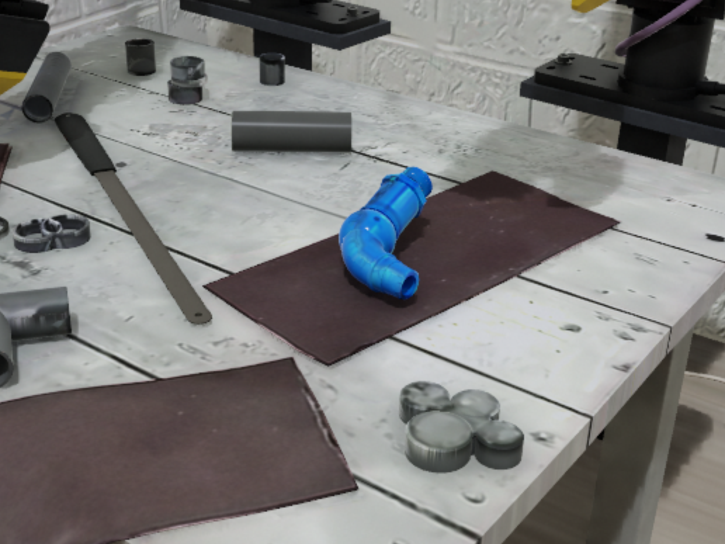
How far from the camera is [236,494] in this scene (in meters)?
0.442

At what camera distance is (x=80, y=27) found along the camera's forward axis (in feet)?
3.973

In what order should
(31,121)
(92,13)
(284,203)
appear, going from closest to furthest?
(284,203) < (31,121) < (92,13)

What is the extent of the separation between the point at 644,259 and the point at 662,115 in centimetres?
22.2

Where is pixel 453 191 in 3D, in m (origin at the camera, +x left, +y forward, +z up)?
(-0.061, 0.717, 0.054)

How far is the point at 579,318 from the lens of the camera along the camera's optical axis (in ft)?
1.899

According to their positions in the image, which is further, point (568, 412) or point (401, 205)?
point (401, 205)

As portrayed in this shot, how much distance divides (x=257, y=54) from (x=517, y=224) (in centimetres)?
49.4

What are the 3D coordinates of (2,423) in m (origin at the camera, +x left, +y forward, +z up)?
(0.161, 0.478, -0.068)

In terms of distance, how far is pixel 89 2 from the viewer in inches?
47.71

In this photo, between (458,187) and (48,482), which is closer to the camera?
(48,482)

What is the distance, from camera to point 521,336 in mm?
560

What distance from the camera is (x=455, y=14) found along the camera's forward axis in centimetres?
118.3

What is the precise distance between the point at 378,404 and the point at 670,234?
0.267 m

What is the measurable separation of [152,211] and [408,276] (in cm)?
19.8

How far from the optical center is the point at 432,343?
1.810ft

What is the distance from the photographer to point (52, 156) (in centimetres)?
75.6
